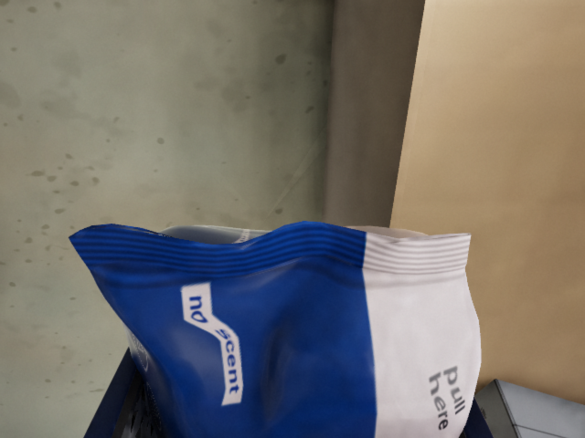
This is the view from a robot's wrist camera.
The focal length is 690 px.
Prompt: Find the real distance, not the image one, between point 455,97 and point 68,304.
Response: 0.254 m

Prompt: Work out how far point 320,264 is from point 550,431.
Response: 0.168 m

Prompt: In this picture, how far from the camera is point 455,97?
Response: 0.169 m

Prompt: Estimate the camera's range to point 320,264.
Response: 0.127 m

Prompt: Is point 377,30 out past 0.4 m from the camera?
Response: no

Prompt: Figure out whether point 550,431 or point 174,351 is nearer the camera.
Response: point 174,351

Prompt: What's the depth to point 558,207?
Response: 0.200 m

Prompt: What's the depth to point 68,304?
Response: 0.355 m

